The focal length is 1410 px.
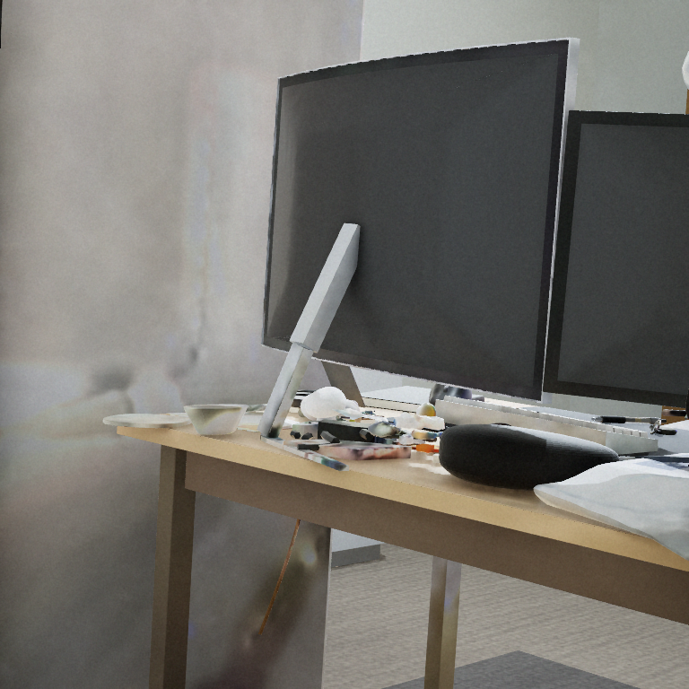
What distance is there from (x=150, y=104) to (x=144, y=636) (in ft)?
2.700

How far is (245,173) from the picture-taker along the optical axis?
7.434 ft

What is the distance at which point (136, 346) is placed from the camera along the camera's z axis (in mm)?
2146

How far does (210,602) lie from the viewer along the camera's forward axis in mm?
2305

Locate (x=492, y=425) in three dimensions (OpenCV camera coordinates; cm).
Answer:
(17.1, 9.4, 163.7)

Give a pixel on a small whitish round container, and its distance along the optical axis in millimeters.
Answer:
[207, 416], 1830 millimeters

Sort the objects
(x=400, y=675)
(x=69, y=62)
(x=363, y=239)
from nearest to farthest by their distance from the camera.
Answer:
1. (x=363, y=239)
2. (x=69, y=62)
3. (x=400, y=675)

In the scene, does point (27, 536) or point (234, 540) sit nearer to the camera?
point (27, 536)

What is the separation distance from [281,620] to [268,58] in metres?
0.945

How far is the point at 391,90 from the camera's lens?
182.2cm

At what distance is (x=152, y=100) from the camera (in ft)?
6.956

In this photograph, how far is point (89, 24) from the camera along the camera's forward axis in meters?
2.027

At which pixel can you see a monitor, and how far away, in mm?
[430, 290], 1717 mm

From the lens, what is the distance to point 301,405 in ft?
6.684

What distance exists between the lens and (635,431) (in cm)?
189.5

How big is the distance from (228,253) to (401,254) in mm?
555

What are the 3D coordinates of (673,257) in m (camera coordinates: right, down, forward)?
(0.346, -0.091, 1.487)

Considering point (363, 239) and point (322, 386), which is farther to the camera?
point (322, 386)

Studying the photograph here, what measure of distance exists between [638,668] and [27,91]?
7.297ft
